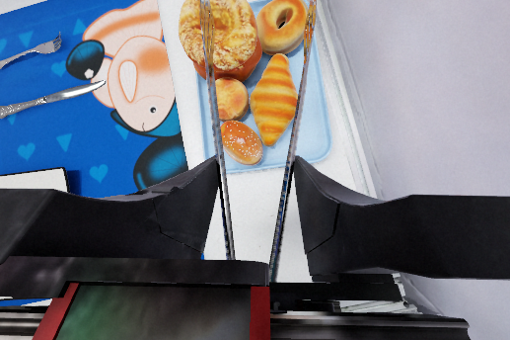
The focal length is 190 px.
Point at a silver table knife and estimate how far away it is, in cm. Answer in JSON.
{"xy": [3, 110], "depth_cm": 37.5}
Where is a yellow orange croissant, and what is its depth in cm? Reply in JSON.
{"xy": [267, 100], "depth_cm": 29.5}
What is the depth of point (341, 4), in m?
0.353
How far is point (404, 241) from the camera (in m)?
0.035
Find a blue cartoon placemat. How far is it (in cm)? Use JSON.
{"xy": [137, 111], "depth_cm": 36.0}
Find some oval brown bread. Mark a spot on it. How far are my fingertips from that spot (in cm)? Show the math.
Where the fingertips would meet: at (255, 157), depth: about 14.5 cm
Oval brown bread: at (237, 132), depth: about 29.6 cm
Forward = object depth - fingertip depth = 29.6 - 14.5 = 15.1 cm
Right of the fingertips: about -3.2 cm
Down from the fingertips: about -3.6 cm
Distance = sqrt(forward^2 + right^2 + down^2) = sqrt(15.1^2 + (-3.2)^2 + (-3.6)^2) = 15.8 cm
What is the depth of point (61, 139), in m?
0.365
